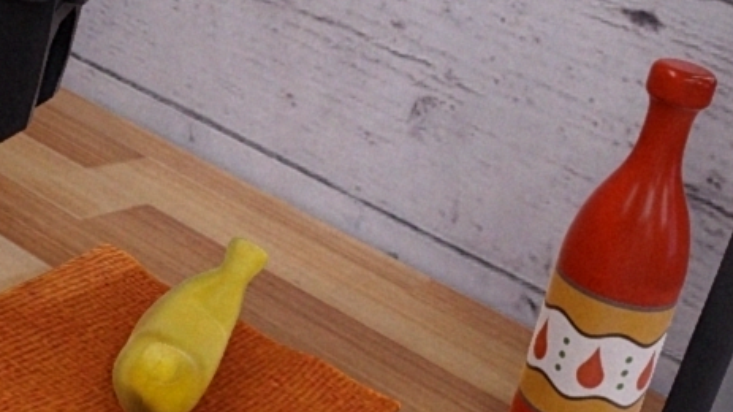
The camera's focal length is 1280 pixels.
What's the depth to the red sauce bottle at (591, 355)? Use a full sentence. The range from the camera to the red sauce bottle at (591, 355) is 12.5 in.
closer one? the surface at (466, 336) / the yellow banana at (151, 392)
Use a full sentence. Weighing the surface at (466, 336) against the yellow banana at (151, 392) for camera distance, the nearer is the yellow banana at (151, 392).
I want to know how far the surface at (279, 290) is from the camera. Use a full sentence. From where the picture was taken, the surface at (279, 290) is about 15.7 in away.
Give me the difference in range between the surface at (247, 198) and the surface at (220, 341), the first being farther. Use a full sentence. The surface at (247, 198) is farther from the camera than the surface at (220, 341) by 5.8 in.
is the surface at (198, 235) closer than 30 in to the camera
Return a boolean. True
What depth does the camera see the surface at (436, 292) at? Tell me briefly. The surface at (436, 292) is at a depth of 16.6 in.
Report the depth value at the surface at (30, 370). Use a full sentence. Looking through the camera, the surface at (30, 370) is about 12.1 in away.
